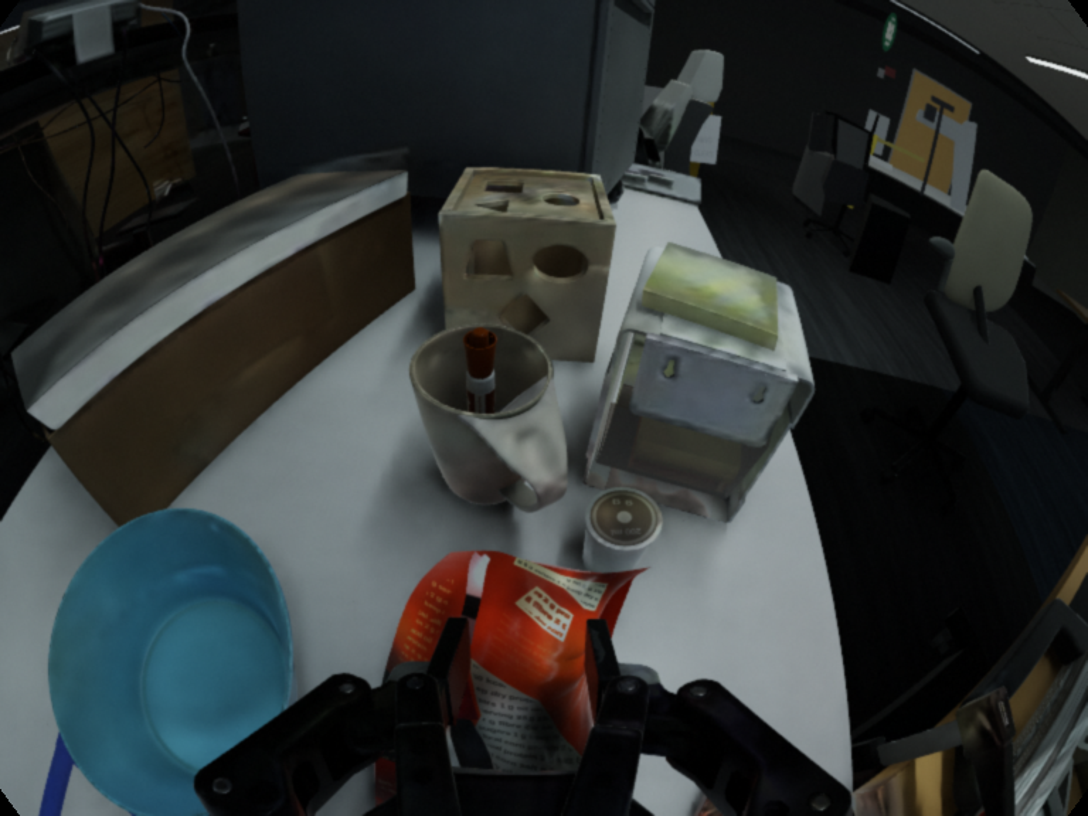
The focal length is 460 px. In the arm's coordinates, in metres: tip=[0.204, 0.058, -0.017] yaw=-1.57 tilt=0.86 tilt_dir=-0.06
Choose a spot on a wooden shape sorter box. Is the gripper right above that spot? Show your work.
Wooden shape sorter box: pixel (506, 288)
Spot straight below the gripper: (525, 651)
Gap right in the image ≈ -0.025 m
Gap up in the image ≈ 0.290 m
Image right, in the arm's axes = (cos(yaw), sin(yaw)) = (cos(-1.57), sin(-1.57)) = (0.001, -1.000)
Image up, in the arm's axes = (-sin(yaw), cos(yaw)) = (1.000, 0.001)
Move = gap right × image right + gap up × image up = -0.025 × (0.001, -1.000) + 0.290 × (1.000, 0.001) = (0.290, 0.025) m
Target = tip + move = (0.204, 0.058) + (0.290, 0.025) = (0.494, 0.083) m
Length of the move = √(0.290² + 0.025²) = 0.291 m
Lined up (within 0.02 m)? 0.291 ≥ 0.02, so no
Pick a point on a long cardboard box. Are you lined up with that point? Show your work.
Long cardboard box: pixel (170, 313)
Spot straight below the gripper: (525, 651)
Gap right in the image ≈ -0.253 m
Gap up in the image ≈ 0.163 m
Image right, in the arm's axes = (cos(yaw), sin(yaw)) = (cos(-1.57), sin(-1.57)) = (0.001, -1.000)
Image up, in the arm's axes = (-sin(yaw), cos(yaw)) = (1.000, 0.001)
Move = gap right × image right + gap up × image up = -0.253 × (0.001, -1.000) + 0.163 × (1.000, 0.001) = (0.163, 0.253) m
Target = tip + move = (0.204, 0.058) + (0.163, 0.253) = (0.367, 0.311) m
Length of the move = √(0.163² + 0.253²) = 0.301 m
Lined up (within 0.02 m)? 0.301 ≥ 0.02, so no
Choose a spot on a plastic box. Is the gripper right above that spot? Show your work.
Plastic box: pixel (743, 417)
Spot straight below the gripper: (525, 651)
Gap right in the image ≈ 0.117 m
Gap up in the image ≈ 0.118 m
Image right, in the arm's axes = (cos(yaw), sin(yaw)) = (cos(-1.57), sin(-1.57)) = (0.001, -1.000)
Image up, in the arm's axes = (-sin(yaw), cos(yaw)) = (1.000, 0.001)
Move = gap right × image right + gap up × image up = 0.117 × (0.001, -1.000) + 0.118 × (1.000, 0.001) = (0.118, -0.117) m
Target = tip + move = (0.204, 0.058) + (0.118, -0.117) = (0.322, -0.059) m
Length of the move = √(0.118² + (-0.117)²) = 0.166 m
Lined up (within 0.02 m)? 0.166 ≥ 0.02, so no
